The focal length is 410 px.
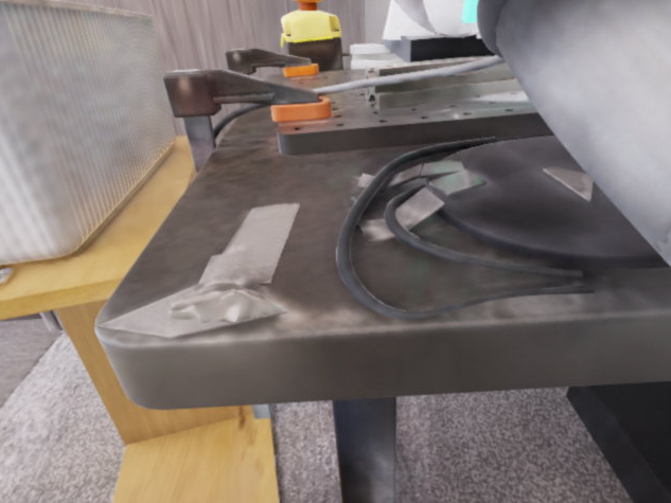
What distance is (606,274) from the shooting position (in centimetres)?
11.5

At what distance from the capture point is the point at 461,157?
0.193 m

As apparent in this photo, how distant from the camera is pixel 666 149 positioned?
78 millimetres

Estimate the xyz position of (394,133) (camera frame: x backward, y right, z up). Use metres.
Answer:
(-0.236, 0.034, 0.068)

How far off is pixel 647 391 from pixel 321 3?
0.937 metres

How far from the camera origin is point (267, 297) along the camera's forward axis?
116mm

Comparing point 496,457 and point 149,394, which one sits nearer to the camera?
point 149,394

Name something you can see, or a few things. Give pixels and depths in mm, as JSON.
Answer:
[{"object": "clamp", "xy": [270, 58], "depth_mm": 452}]

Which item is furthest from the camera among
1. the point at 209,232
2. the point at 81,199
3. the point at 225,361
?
the point at 81,199

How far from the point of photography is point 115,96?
14.86 inches

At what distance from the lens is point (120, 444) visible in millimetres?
935

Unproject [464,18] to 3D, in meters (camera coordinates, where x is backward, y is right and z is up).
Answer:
(-0.296, 0.093, 0.168)

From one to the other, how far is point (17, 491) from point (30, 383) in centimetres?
34.2

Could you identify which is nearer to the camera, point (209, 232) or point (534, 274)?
point (534, 274)

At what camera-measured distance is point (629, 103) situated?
8.4 centimetres

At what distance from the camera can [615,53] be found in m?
0.088

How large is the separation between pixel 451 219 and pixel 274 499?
2.688ft

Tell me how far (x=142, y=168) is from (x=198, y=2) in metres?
0.507
